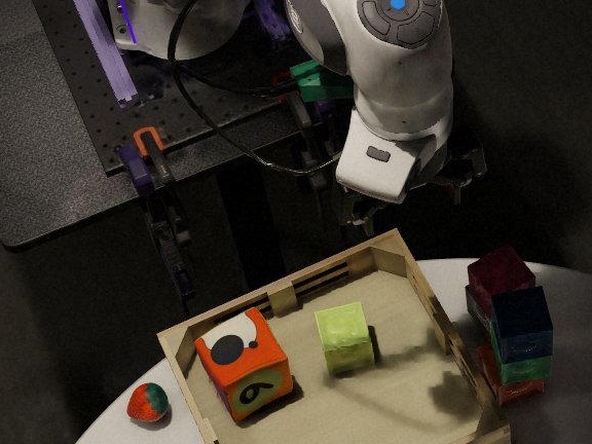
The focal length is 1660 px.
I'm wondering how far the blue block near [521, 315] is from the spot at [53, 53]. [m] 0.77
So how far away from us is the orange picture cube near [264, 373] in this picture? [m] 1.79
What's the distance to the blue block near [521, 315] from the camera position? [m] 1.69
